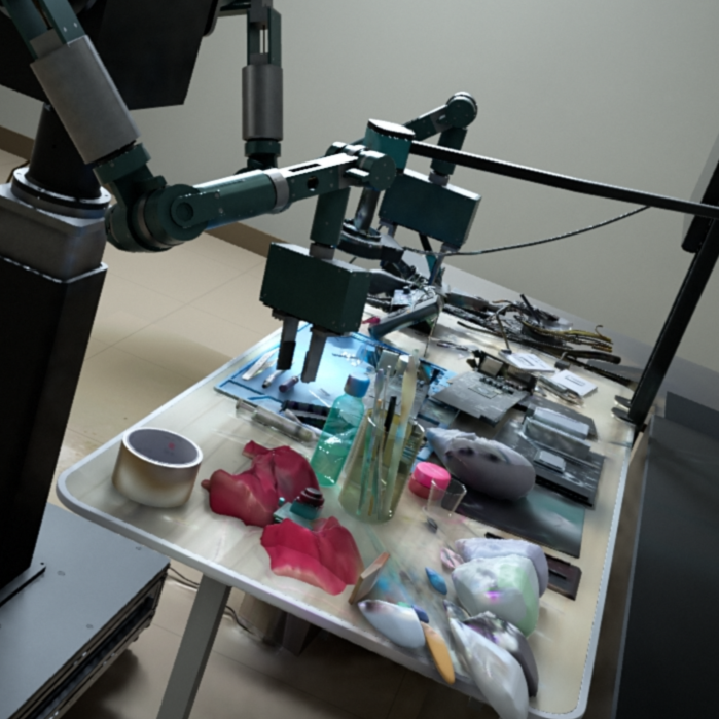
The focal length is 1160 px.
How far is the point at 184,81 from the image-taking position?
167.7cm

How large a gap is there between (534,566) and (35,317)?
2.537 feet

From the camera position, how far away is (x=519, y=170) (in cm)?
164.5

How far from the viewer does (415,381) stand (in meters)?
1.366

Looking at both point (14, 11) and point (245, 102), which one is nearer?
point (14, 11)

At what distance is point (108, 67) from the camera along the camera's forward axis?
4.726ft

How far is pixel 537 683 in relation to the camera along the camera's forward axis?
1142 mm

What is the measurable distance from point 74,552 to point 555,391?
2.879 ft

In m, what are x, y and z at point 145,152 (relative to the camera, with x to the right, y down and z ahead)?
(-0.225, -0.218, 1.218)

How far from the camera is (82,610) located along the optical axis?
183.3 centimetres

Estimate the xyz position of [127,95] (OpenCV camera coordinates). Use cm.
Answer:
(-30.5, -34.7, 151.9)

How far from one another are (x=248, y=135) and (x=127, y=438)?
740 millimetres

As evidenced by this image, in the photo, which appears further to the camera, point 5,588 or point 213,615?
point 5,588

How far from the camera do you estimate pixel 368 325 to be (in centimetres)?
199.7

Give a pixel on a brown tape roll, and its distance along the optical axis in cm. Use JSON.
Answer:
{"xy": [144, 466], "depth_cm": 122.1}

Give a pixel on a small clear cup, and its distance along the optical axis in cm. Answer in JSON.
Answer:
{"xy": [445, 499], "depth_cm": 141.6}

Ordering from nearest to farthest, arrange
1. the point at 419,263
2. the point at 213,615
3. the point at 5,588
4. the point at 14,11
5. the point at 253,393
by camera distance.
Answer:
the point at 14,11
the point at 213,615
the point at 253,393
the point at 5,588
the point at 419,263

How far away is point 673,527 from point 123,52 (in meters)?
1.032

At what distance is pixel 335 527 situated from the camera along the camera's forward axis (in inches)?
49.72
